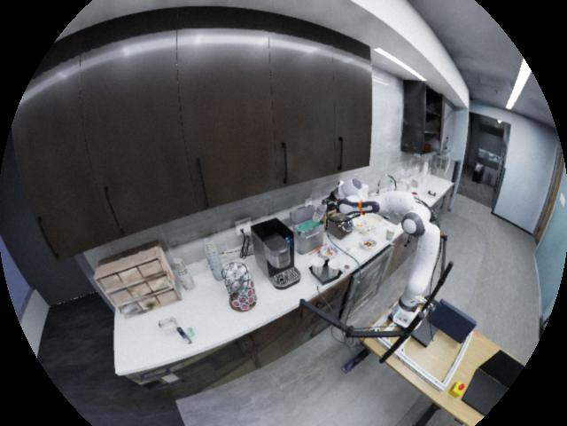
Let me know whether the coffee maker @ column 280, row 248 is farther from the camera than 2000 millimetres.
nope
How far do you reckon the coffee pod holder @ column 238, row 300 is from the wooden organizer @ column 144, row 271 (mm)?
The distance is about 586 millimetres.
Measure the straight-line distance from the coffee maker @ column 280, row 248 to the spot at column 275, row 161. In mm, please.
My estimate is 472 millimetres.
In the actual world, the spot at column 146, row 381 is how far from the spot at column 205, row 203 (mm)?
Looks like 1238 millimetres.
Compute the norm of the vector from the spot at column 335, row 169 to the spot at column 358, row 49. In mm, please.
About 917 millimetres.
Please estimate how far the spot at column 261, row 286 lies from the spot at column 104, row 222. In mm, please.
I get 1004 millimetres.
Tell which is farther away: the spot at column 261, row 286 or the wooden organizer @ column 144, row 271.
The spot at column 261, row 286, it's more distant.
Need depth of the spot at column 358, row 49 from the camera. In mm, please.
It's about 973 millimetres away.
